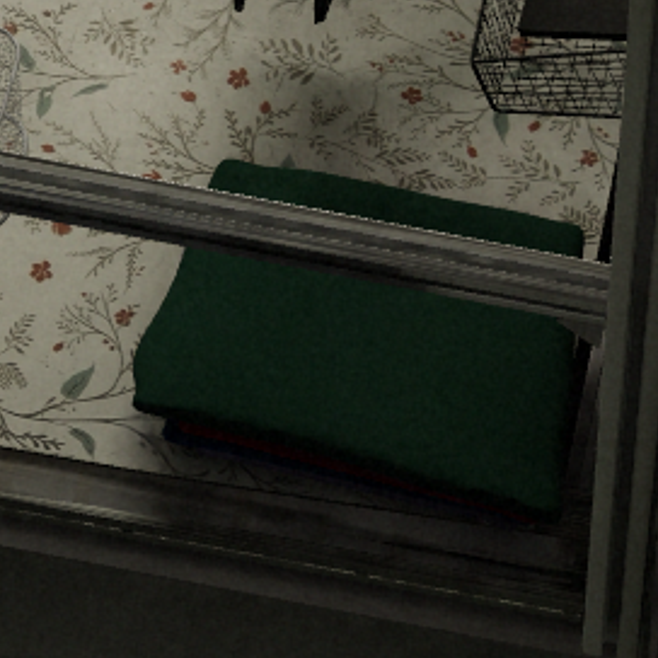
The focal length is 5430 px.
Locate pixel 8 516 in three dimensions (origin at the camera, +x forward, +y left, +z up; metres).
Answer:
(3.933, 0.232, -0.136)

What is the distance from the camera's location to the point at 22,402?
3.886 meters

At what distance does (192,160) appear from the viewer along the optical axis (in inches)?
156.59

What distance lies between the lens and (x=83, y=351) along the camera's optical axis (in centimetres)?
390.5

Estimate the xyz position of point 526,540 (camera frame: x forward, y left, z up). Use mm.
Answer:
(3845, -139, -149)

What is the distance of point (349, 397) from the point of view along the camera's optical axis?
381.9cm

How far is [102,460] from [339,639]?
0.805 meters

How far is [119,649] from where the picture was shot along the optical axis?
4.628 meters

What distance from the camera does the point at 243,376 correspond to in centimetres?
382.6

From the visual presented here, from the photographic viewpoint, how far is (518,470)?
379.4cm

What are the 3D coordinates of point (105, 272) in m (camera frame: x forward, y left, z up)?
(3.935, 0.162, 0.041)

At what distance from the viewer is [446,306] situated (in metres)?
3.853

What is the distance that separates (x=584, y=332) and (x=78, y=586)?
1296 millimetres

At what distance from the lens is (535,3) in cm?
373.6
